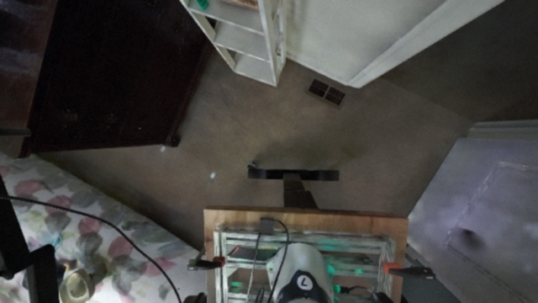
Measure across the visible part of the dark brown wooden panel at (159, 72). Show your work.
Actual size: about 14.9 cm
Edge pixels: (143, 67), (169, 76)
Size in pixels = sqrt((169 - 143)^2 + (76 - 67)^2) = 28 px
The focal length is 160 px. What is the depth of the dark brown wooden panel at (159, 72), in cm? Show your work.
Distance from the camera = focal length * actual size / size in pixels = 160 * 14.9 / 28 = 85.1 cm
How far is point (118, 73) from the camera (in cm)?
70.1
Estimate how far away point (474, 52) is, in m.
1.02
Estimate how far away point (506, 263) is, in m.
0.68
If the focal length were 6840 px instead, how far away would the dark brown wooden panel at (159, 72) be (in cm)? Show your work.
Distance from the camera = focal length * actual size / size in pixels = 6840 * 14.9 / 28 = 3639.9 cm
